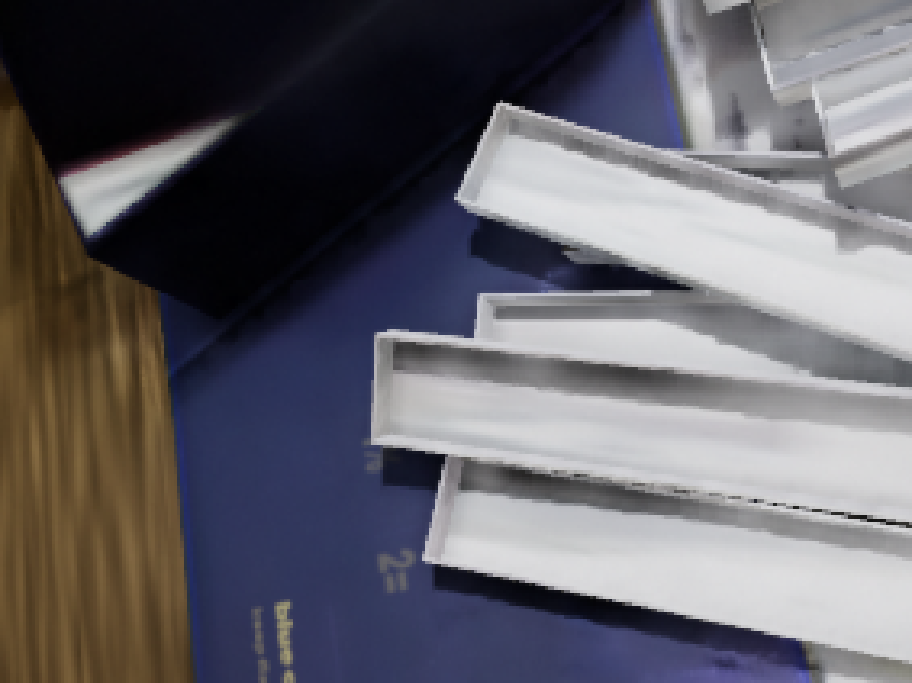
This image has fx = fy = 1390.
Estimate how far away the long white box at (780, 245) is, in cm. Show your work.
Physical size ≈ 5.8 cm
Edges: (759, 308), (799, 190)
Apparent size = √((799 − 759)² + (308 − 190)²) = 125 px
Depth = focal length × physical size ÷ apparent size = 1390 × 5.8 ÷ 125 = 64.5 cm
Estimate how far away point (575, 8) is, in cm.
72.4
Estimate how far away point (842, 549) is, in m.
0.61
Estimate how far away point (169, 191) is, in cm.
66.7
